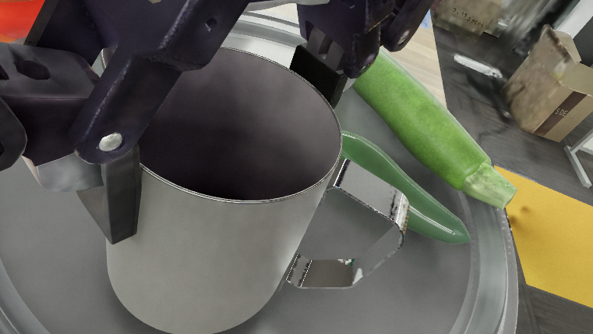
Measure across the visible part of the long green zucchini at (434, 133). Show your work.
Real span ≈ 4.0 cm
Opposite edges: (411, 154), (453, 117)
Span in pixels = √((453 − 411)² + (154 − 117)²) = 56 px
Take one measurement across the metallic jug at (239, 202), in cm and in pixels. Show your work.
Real span ≈ 9.8 cm
Opposite edges: (120, 301), (338, 121)
Span in pixels = √((338 − 120)² + (301 − 121)²) = 283 px
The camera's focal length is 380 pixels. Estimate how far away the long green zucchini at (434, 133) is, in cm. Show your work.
Distance from the camera = focal length × real span ÷ span in pixels = 380 × 4.0 ÷ 56 = 27.1 cm
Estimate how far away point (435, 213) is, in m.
0.224
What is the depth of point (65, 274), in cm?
15.5
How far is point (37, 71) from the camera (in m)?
0.068
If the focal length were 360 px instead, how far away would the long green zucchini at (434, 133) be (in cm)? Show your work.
Distance from the camera = focal length × real span ÷ span in pixels = 360 × 4.0 ÷ 56 = 25.7 cm
